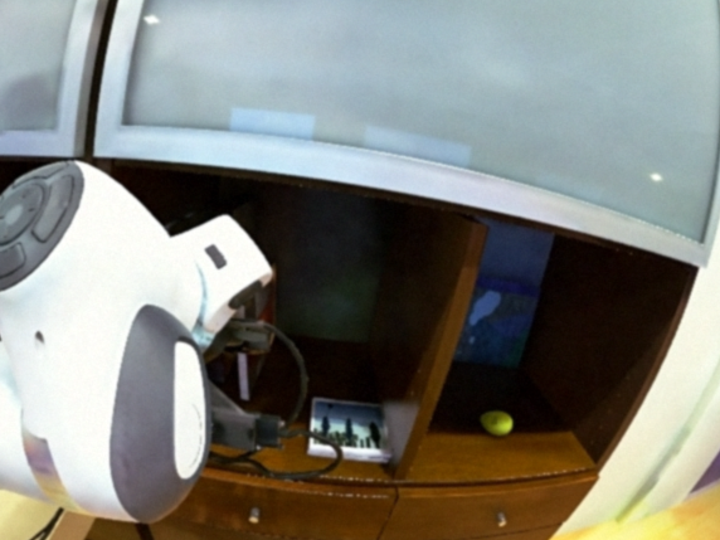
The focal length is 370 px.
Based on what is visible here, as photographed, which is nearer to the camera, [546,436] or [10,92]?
[10,92]

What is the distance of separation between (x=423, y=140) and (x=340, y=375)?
457 millimetres

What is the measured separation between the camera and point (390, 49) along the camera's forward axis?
251 mm

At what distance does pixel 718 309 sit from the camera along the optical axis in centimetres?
96.2

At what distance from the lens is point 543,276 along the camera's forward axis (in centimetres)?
73.1

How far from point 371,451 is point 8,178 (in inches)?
29.30

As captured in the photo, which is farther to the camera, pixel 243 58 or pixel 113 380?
pixel 243 58

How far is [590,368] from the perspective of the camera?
53.3 cm

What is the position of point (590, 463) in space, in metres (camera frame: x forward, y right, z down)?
(0.457, 0.378, 0.312)

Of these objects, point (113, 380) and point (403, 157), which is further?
point (403, 157)

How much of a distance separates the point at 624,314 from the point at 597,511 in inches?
63.07

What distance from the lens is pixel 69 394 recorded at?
10.4 cm

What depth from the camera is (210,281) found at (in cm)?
24.2

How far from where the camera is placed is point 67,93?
0.228m

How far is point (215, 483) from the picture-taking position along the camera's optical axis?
37.4cm

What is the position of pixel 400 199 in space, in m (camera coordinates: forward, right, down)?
(0.301, 0.034, -0.059)

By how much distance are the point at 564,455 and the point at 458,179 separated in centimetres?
49.0

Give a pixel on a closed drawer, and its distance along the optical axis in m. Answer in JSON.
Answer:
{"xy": [290, 510], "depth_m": 0.396}

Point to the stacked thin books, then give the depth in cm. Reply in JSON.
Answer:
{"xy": [361, 439], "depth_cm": 45.0}
